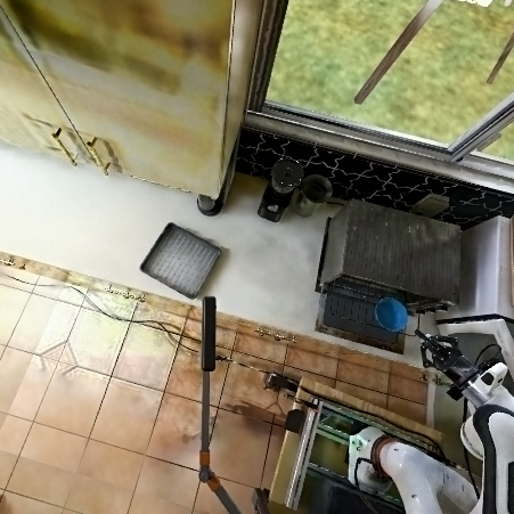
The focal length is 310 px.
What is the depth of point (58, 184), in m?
1.41
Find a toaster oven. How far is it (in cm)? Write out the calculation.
Location: (383, 260)
Opposite edges: (369, 346), (403, 211)
Size in pixels = √((403 − 369)² + (346 − 211)²) = 139 px
Physical size ≈ 52.8 cm
Depth = focal length × physical size / size in pixels = 310 × 52.8 / 139 = 117.8 cm
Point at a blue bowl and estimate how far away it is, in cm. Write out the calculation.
Location: (389, 315)
Opposite edges: (384, 328), (398, 301)
Size in pixels = √((398 − 384)² + (328 − 301)²) = 30 px
Physical size ≈ 11.1 cm
Depth = focal length × physical size / size in pixels = 310 × 11.1 / 30 = 114.7 cm
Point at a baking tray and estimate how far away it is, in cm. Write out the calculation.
Location: (185, 274)
Opposite edges: (154, 244), (208, 275)
Size in pixels = √((208 − 154)² + (275 − 244)²) = 62 px
Physical size ≈ 26.5 cm
Depth = focal length × physical size / size in pixels = 310 × 26.5 / 62 = 132.5 cm
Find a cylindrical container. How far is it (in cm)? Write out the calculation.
Location: (321, 187)
Opposite edges: (294, 210), (325, 178)
Size in pixels = √((325 − 294)² + (210 − 178)²) = 45 px
Physical size ≈ 19.4 cm
Depth = focal length × physical size / size in pixels = 310 × 19.4 / 45 = 133.6 cm
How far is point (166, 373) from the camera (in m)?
2.04
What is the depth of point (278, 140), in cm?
119.5
